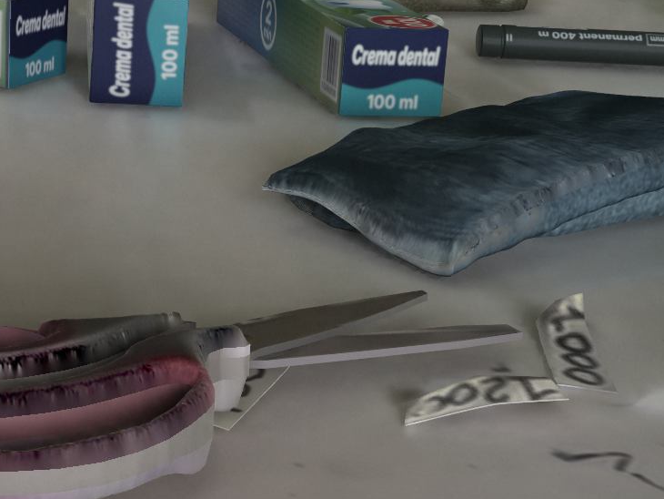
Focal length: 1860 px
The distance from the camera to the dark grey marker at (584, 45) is 80.1cm.
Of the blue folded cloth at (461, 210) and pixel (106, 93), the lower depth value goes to the blue folded cloth at (461, 210).
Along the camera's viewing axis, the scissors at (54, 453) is 31.4cm out.
